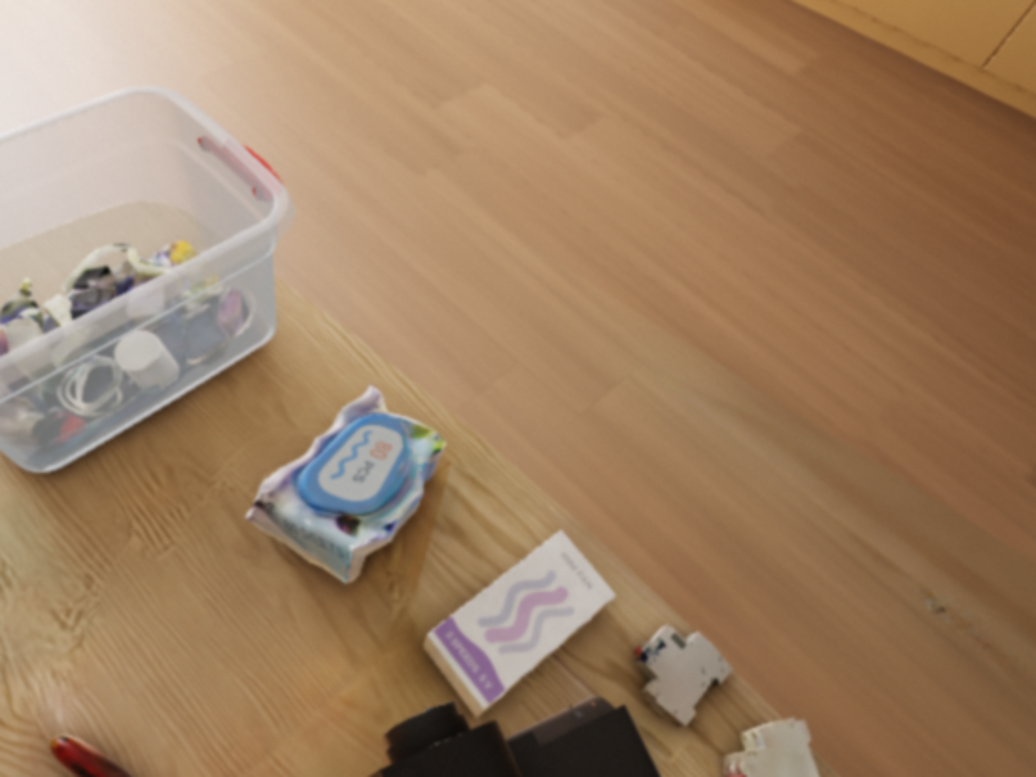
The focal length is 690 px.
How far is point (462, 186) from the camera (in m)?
1.550
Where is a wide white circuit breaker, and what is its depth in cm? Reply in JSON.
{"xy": [764, 770], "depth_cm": 55.8}
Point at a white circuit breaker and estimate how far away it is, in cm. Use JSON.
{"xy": [672, 662], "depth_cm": 61.1}
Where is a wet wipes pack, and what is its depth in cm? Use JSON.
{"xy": [379, 477], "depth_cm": 61.7}
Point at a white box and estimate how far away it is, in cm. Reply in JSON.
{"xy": [551, 575], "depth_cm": 60.9}
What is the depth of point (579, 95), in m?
1.780
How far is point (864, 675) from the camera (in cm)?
109.5
